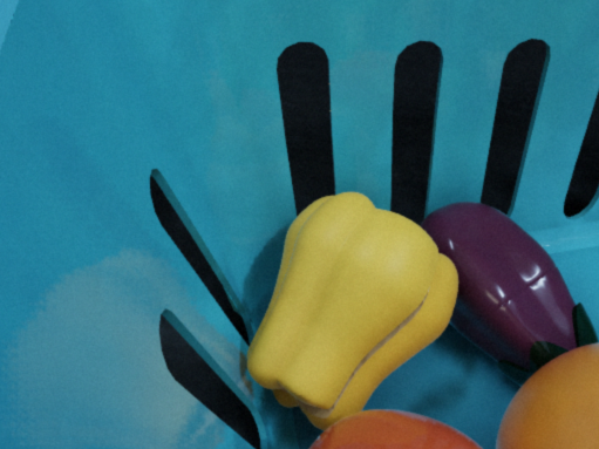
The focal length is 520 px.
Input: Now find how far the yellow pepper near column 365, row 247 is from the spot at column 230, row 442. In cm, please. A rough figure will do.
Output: ~5 centimeters
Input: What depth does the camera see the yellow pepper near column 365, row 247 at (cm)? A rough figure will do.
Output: ~13 centimeters
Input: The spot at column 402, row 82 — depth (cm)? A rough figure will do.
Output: ~26 centimeters
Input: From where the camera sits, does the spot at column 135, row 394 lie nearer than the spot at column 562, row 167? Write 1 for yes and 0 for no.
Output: 1
